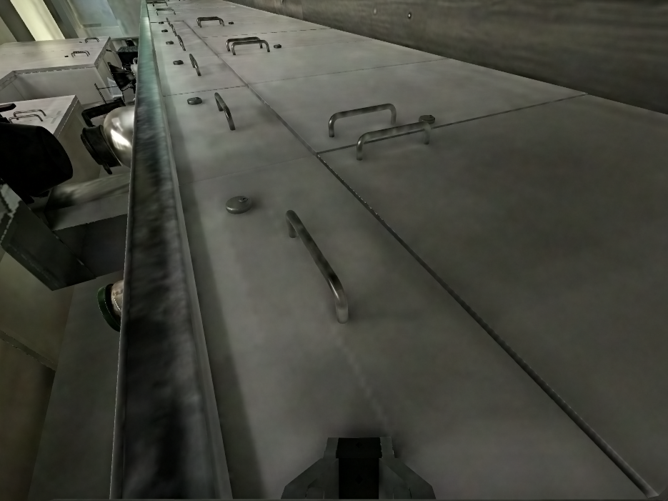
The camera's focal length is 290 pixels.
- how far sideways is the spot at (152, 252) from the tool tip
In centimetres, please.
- That's 16.4 cm left.
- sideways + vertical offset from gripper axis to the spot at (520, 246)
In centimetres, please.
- Shift 13.4 cm right and 10.4 cm up.
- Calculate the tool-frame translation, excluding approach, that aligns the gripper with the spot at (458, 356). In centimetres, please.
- Go 5.9 cm right and 3.2 cm up.
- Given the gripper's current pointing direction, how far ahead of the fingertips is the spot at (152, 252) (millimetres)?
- Roughly 95 mm.
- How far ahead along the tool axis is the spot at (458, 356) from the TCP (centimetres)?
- About 3.9 cm along the axis.
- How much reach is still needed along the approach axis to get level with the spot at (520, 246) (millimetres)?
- 109 mm or so.
